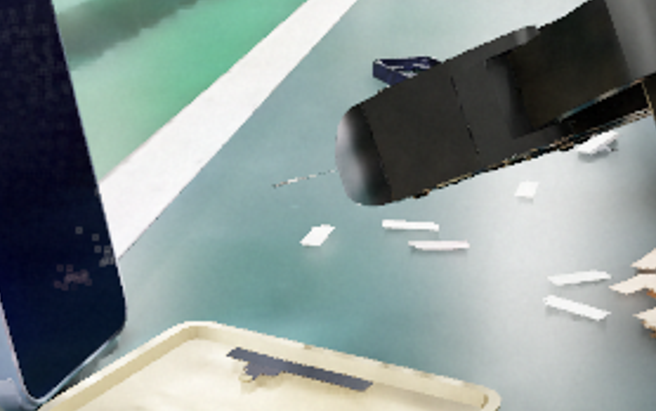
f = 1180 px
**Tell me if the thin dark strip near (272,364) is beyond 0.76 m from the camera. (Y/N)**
N.

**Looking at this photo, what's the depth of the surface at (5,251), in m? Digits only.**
0.318

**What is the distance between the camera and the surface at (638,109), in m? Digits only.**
0.258

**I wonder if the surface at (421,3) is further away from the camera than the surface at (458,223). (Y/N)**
Y.

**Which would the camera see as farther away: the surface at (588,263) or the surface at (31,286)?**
surface at (588,263)

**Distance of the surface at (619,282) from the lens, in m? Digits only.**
0.427

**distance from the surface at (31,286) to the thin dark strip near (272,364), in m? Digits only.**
0.071

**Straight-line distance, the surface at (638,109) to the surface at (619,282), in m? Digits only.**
0.179

